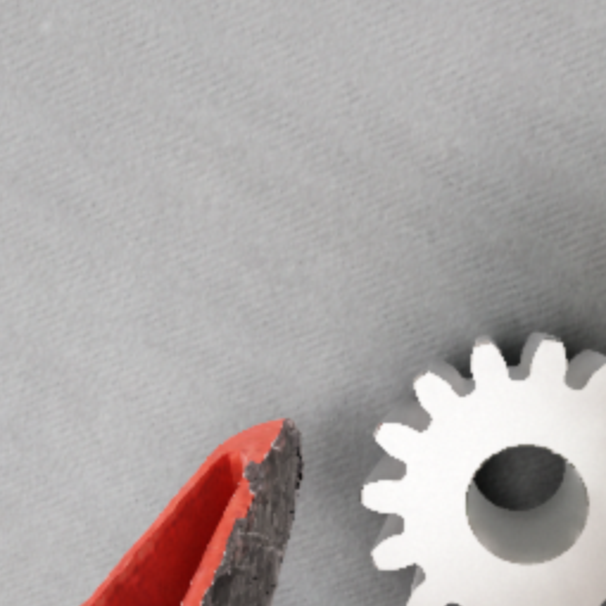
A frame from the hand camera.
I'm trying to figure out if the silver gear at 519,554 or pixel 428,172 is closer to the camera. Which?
silver gear at 519,554
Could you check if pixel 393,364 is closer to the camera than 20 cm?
yep
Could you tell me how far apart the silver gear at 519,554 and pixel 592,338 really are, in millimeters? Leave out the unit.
38
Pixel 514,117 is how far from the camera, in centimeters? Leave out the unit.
11.5
